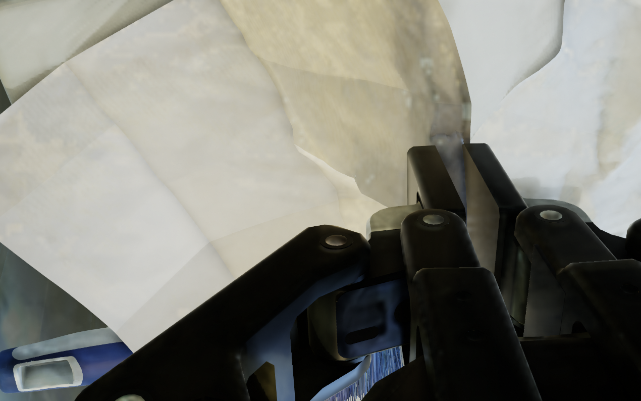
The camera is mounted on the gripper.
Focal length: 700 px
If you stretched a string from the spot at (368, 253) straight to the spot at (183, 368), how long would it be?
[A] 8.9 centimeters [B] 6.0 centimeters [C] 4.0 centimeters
[C] 4.0 centimeters

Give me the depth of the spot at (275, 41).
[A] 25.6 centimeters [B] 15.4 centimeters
[A] 25.6 centimeters

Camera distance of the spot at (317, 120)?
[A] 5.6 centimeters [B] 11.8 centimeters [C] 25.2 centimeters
[C] 25.2 centimeters

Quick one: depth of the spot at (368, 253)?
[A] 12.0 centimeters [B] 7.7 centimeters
[A] 12.0 centimeters

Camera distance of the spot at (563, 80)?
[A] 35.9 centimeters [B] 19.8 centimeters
[A] 35.9 centimeters

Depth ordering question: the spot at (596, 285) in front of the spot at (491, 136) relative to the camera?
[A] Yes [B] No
[A] Yes

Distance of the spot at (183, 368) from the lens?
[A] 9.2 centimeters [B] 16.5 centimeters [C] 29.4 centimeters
[A] 9.2 centimeters

